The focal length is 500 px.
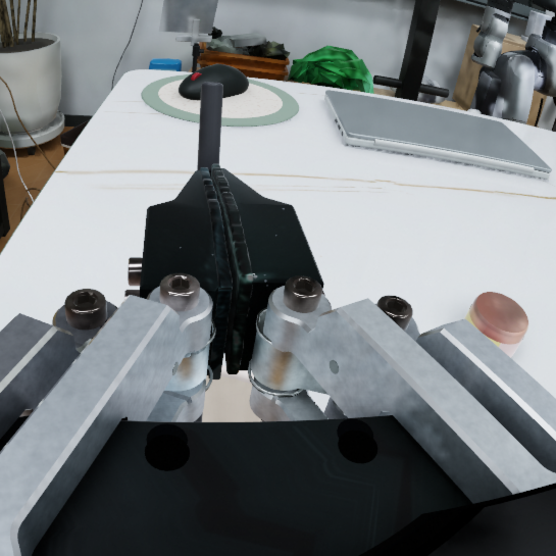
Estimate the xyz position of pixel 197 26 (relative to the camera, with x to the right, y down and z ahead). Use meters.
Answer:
(-0.262, -0.903, 1.634)

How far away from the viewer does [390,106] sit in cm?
69.0

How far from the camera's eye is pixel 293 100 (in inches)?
26.92

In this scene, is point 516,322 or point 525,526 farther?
point 516,322

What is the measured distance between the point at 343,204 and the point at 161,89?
344mm

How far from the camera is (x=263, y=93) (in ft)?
2.27

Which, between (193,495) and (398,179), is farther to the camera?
(398,179)

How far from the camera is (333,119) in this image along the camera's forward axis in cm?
65.3

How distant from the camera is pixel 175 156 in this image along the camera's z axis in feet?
1.63

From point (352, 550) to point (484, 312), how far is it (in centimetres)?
31.7

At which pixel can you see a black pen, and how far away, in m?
(212, 108), 0.121 m

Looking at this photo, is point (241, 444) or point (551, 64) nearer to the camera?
point (241, 444)

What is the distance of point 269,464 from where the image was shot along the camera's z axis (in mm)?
48

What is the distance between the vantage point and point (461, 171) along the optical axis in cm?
58.8

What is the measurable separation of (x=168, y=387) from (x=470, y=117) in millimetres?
774

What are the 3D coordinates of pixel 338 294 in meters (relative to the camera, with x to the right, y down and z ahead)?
(0.044, 0.012, 0.363)

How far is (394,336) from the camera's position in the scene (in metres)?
0.06

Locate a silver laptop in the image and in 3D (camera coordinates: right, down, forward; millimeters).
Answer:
[410,122], at (184, -204, 646)

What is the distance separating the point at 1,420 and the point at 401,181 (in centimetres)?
53.1
